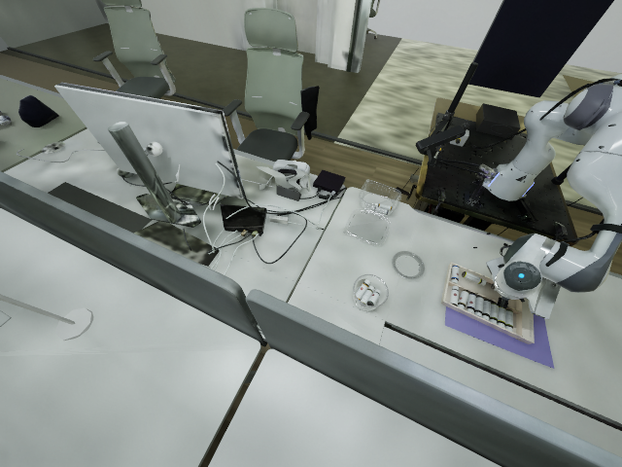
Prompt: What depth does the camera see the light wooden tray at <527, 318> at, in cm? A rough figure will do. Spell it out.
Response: eighty centimetres

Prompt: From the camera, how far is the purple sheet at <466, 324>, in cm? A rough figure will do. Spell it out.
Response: eighty-one centimetres

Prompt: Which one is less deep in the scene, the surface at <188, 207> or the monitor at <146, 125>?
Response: the monitor at <146, 125>

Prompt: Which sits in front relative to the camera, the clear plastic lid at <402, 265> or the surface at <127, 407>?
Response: the surface at <127, 407>

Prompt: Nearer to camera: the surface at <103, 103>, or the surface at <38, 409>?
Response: the surface at <38, 409>

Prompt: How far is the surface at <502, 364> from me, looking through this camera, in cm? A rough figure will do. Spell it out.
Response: seventy-four centimetres

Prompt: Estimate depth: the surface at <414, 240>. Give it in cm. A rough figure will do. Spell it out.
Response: one hundred two centimetres

